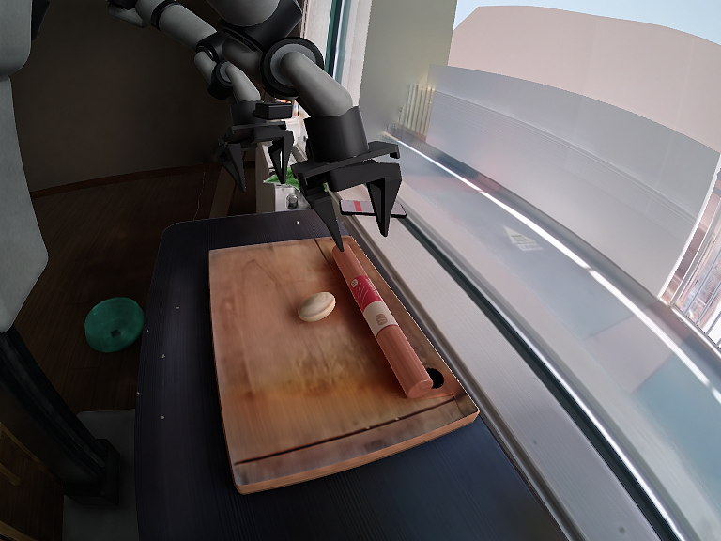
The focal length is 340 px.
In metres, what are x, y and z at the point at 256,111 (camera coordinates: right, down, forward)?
(-0.149, -0.228, 0.433)

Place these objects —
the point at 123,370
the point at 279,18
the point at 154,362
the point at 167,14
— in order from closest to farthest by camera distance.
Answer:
1. the point at 279,18
2. the point at 154,362
3. the point at 167,14
4. the point at 123,370

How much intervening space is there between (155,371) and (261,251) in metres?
0.269

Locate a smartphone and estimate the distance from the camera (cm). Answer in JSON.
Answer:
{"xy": [351, 210], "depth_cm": 75.8}

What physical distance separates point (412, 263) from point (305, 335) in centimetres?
28.3

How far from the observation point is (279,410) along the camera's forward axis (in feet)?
1.022

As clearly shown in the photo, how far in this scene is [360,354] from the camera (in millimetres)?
389

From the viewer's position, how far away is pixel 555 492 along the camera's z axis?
26.9cm

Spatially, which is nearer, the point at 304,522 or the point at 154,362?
the point at 304,522

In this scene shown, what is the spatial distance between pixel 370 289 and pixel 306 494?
26.4 cm

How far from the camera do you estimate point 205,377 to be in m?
0.355

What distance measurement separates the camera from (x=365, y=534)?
0.234m

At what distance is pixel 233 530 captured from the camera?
0.720ft

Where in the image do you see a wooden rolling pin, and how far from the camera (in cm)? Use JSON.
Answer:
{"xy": [370, 306], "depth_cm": 42.0}

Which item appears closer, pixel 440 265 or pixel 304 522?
pixel 304 522

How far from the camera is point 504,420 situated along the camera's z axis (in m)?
0.352

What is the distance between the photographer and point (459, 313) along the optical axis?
1.681 ft

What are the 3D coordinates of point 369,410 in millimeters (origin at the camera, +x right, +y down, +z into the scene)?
(9, 143, 325)

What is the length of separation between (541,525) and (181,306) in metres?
0.530
